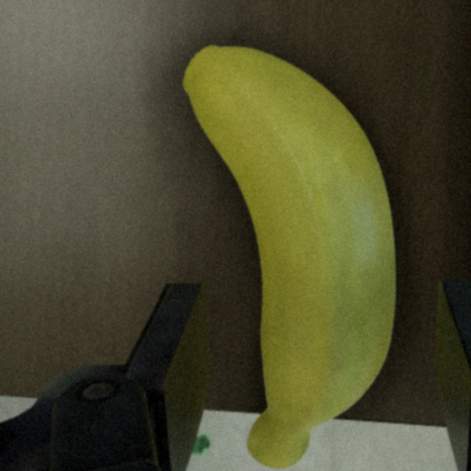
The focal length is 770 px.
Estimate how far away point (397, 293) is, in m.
0.187
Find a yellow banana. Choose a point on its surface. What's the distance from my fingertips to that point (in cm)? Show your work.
Where the fingertips would meet: pixel (324, 323), depth ≈ 15.3 cm
Yellow banana: pixel (311, 278), depth ≈ 15.2 cm
Forward = object depth − fingertip depth = 15.2 − 15.3 = -0.1 cm
Right of the fingertips ≈ -0.2 cm
Down from the fingertips ≈ -0.9 cm
Straight-line distance = √(forward² + right² + down²) = √((-0.1)² + (-0.2)² + (-0.9)²) = 0.9 cm
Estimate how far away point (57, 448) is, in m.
0.094
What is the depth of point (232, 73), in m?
0.154
